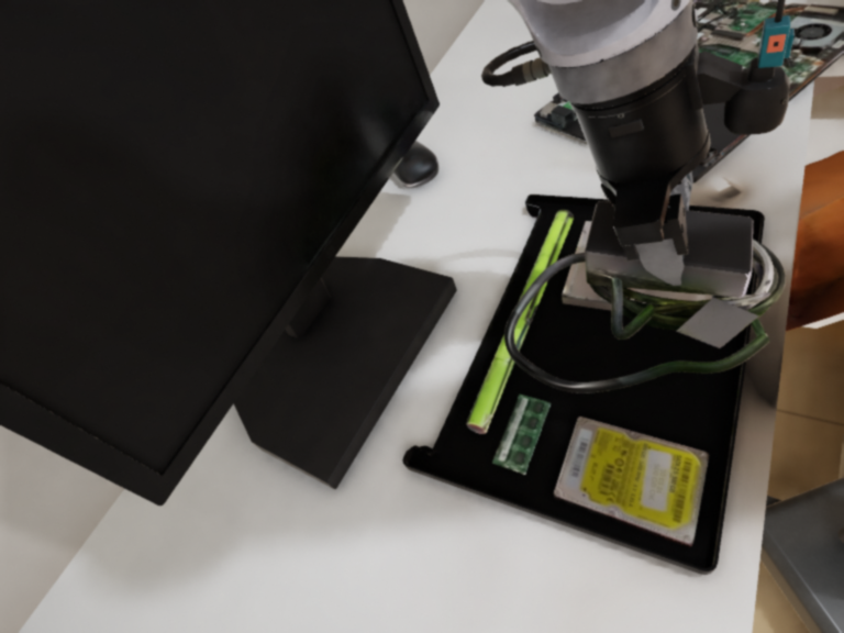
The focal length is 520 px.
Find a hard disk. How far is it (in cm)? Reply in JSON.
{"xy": [598, 482], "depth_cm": 38.8}
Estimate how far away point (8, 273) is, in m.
0.25
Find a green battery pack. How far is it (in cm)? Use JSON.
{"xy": [477, 425], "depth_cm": 43.1}
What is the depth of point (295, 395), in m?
0.50
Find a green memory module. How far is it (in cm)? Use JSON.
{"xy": [515, 433], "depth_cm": 43.4}
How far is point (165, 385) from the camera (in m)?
0.33
